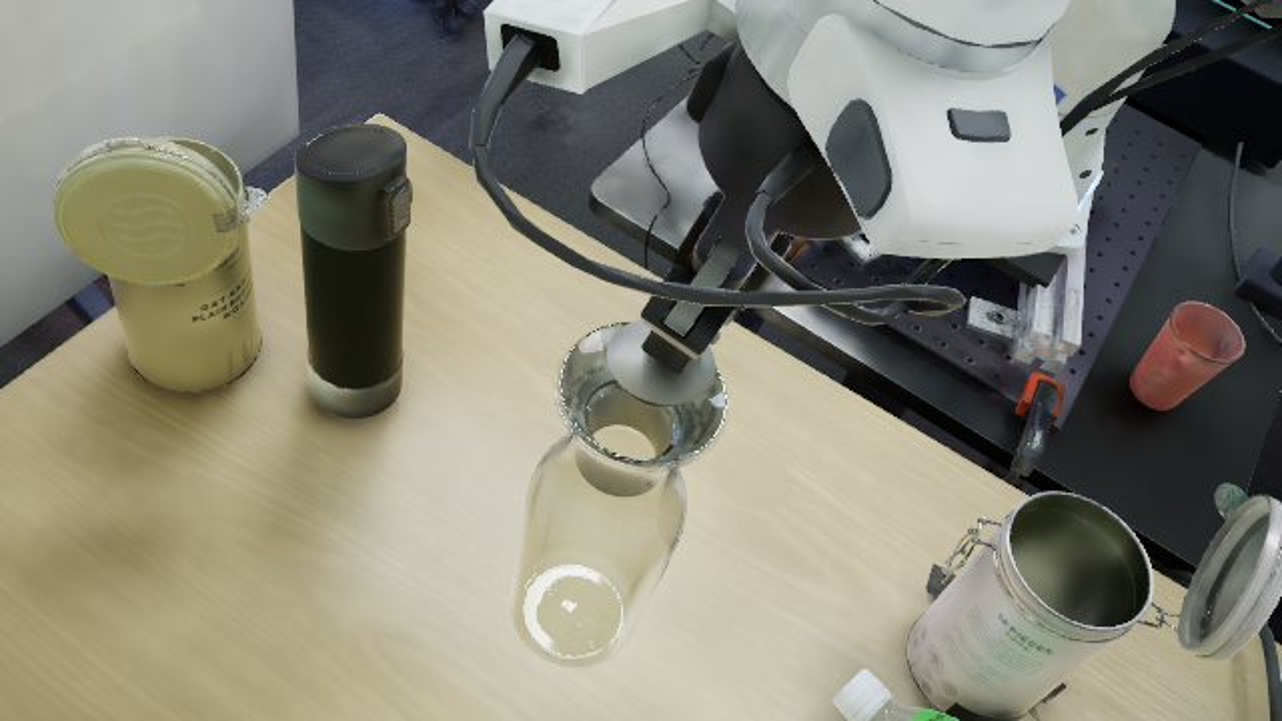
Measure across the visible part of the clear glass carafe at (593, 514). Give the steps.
Real size ≈ 8.6 cm
Edges: (527, 493), (678, 542)
Size in pixels = √((678 − 527)² + (542 − 493)²) = 159 px
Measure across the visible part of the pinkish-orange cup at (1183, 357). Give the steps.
Real size ≈ 5.6 cm
Edges: (1161, 328), (1203, 383)
Size in pixels = √((1203 − 1161)² + (383 − 328)²) = 69 px
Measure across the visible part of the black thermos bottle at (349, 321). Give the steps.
Real size ≈ 6.0 cm
Edges: (306, 321), (402, 321)
Size in pixels = 402 − 306 = 96 px
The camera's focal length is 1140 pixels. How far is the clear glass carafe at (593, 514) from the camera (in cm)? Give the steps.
Depth = focal length × real size / size in pixels = 1140 × 8.6 / 159 = 61.7 cm
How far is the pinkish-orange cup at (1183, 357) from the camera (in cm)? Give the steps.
Depth = focal length × real size / size in pixels = 1140 × 5.6 / 69 = 92.5 cm
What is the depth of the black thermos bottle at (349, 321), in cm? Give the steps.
Depth = focal length × real size / size in pixels = 1140 × 6.0 / 96 = 71.2 cm
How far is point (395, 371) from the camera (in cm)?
78.8
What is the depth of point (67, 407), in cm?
76.5
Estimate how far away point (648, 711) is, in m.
0.712
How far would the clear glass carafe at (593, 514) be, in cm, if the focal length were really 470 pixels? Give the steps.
Depth = focal length × real size / size in pixels = 470 × 8.6 / 159 = 25.4 cm
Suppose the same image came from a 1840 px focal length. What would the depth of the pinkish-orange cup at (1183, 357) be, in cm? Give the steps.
Depth = focal length × real size / size in pixels = 1840 × 5.6 / 69 = 149.3 cm
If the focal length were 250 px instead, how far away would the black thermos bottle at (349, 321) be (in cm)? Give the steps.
Depth = focal length × real size / size in pixels = 250 × 6.0 / 96 = 15.6 cm
